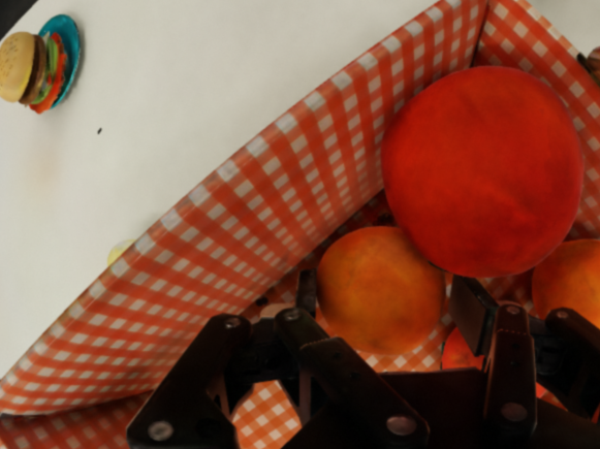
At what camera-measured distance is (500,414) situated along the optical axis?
0.07 meters

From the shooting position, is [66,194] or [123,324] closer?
[123,324]

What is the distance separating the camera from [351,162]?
5.70 inches

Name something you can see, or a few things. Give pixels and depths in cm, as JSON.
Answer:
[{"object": "toy hamburger", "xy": [33, 79], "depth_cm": 27.3}]

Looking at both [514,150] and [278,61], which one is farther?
[278,61]

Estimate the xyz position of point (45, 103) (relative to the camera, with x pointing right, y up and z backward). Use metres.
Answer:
(-0.245, 0.112, -0.300)

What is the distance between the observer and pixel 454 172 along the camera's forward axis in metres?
0.11

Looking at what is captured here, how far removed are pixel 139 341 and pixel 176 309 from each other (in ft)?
0.07

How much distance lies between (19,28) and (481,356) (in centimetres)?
55.0

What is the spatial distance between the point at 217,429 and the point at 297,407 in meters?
0.04

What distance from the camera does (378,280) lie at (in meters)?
0.14

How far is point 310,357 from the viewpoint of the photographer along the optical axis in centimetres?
9.3

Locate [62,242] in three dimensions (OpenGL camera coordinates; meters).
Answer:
(-0.242, -0.020, -0.341)

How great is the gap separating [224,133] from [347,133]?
0.14 metres

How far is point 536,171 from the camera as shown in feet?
0.33

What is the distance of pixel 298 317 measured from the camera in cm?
11.8

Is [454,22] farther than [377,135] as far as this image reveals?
No

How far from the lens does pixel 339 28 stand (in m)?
0.21
